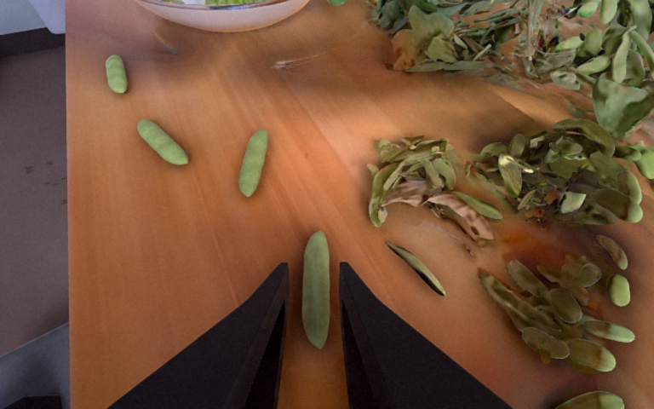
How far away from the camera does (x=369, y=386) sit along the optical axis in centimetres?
8.6

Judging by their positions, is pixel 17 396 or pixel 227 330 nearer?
pixel 227 330

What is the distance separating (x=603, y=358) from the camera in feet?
0.378

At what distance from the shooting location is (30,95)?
1.352 meters

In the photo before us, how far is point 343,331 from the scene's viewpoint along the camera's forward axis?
0.324 ft

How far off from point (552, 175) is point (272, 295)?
15.9 centimetres

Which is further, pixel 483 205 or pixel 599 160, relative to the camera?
pixel 599 160

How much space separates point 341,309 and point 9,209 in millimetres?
1472

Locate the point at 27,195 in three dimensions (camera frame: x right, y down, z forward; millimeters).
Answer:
(-1129, -34, 1038)

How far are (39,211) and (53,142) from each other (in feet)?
1.214

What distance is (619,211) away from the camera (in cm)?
12.8

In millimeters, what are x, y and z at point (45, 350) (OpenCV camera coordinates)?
(-616, 320, 603)

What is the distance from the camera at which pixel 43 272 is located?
0.884 metres

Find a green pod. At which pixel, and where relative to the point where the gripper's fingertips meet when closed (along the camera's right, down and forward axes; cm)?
(312, 314), offset (-0.1, 1.9, 0.5)

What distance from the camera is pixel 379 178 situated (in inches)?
6.01

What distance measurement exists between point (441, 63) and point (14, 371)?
0.956 metres

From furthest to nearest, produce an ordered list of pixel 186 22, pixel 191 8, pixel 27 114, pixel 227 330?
pixel 27 114 → pixel 186 22 → pixel 191 8 → pixel 227 330

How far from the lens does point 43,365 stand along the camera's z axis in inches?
23.13
